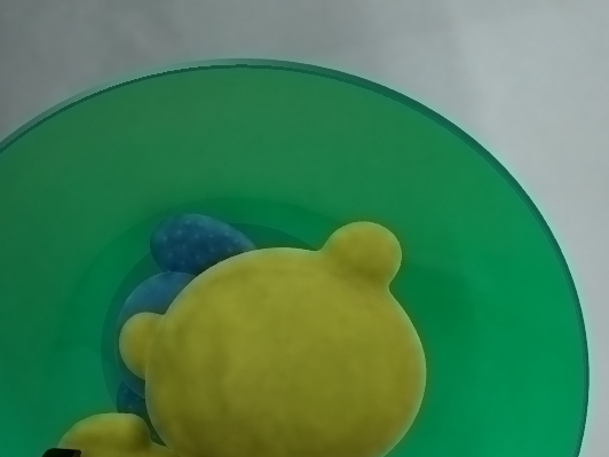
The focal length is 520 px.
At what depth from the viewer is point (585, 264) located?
189 millimetres

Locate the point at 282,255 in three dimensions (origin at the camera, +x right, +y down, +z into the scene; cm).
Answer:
(-0.3, 0.4, 7.9)

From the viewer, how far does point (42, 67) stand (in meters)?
0.154

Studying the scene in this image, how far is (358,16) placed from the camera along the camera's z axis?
0.556 ft

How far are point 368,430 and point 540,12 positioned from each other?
180 mm

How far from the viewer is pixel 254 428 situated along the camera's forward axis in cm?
6.9

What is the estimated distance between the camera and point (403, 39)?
172mm

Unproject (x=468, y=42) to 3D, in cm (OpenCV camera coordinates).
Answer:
(6.1, -6.7, 17.6)

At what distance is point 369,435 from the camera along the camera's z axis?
7.1 cm

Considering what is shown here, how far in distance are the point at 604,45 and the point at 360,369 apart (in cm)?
19.3

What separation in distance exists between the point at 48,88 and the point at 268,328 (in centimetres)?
13.1

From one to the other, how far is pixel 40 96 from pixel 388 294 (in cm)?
13.7

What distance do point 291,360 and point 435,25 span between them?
0.484ft

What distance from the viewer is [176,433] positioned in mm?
74

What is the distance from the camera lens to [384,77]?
172 mm

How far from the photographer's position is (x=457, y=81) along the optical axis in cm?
17.6

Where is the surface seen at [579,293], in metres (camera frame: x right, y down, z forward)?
(0.112, 0.023, 0.190)
